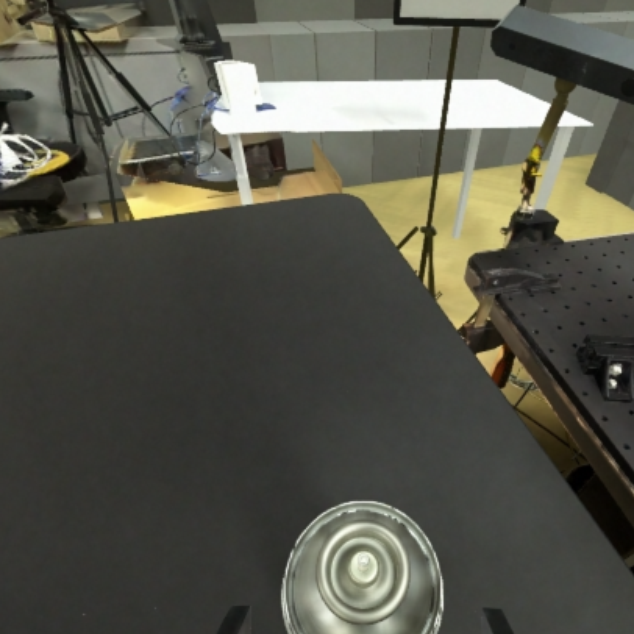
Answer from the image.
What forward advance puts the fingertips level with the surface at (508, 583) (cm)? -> 13.0 cm
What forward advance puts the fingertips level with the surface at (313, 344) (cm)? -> 30.1 cm
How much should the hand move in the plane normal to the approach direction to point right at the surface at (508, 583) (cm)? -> right by 10.5 cm, then down by 6.9 cm
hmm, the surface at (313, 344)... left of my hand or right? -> left
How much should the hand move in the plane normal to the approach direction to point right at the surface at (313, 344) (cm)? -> left by 6.1 cm, then up by 10.7 cm
